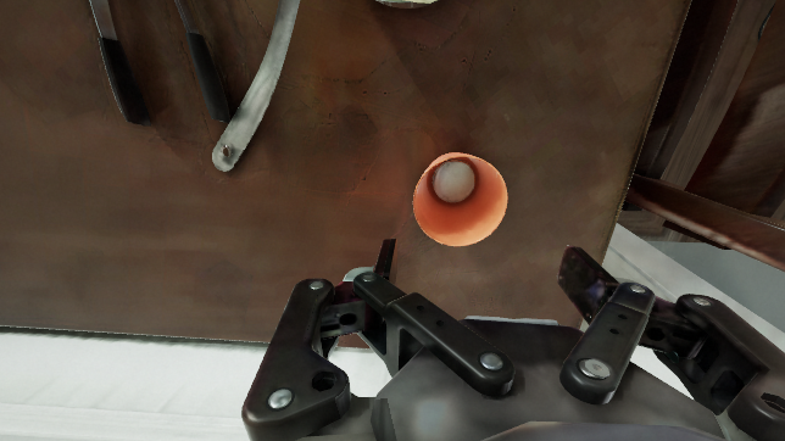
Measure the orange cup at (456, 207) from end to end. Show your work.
Real size: about 8.0 cm
Edge pixels: (439, 242), (481, 158)
Size in the image = sqrt((481 - 439)^2 + (242 - 158)^2) = 94 px
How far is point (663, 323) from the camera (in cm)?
11.0
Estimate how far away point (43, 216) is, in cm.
37.3
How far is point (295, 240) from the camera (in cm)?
36.9
